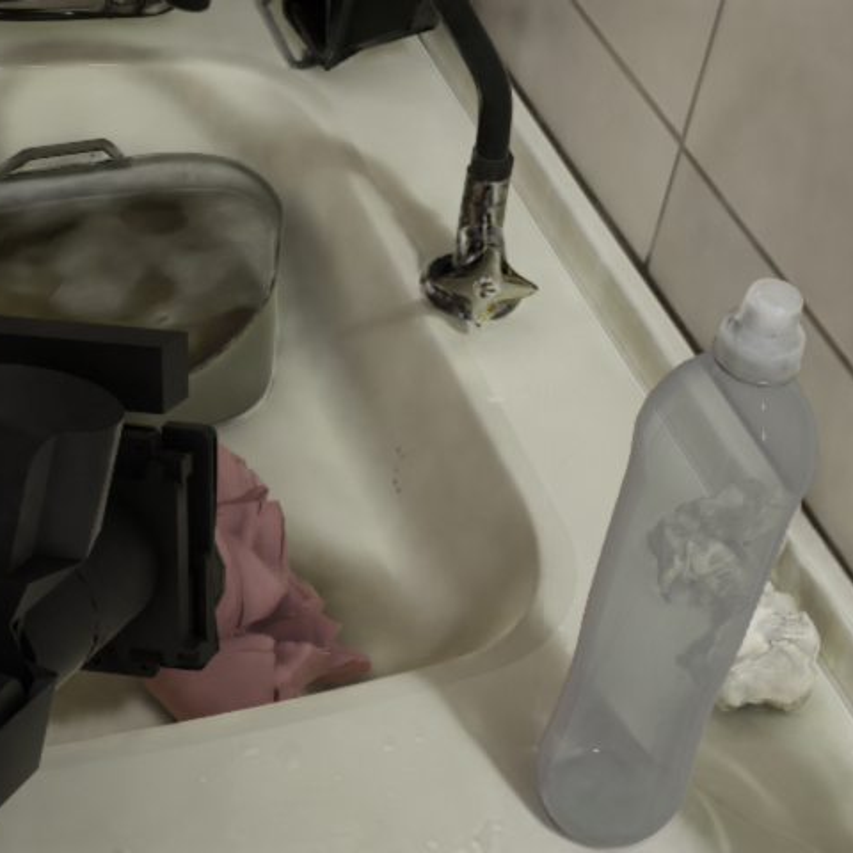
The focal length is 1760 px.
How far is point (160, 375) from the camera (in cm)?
63.1
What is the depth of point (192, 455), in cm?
69.8
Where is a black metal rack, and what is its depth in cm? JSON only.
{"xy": [6, 13], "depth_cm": 102.3}
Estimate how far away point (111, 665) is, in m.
0.709
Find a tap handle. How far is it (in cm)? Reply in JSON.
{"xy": [496, 278], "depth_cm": 87.4}
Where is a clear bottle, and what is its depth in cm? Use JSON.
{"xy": [656, 571], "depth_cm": 58.5}
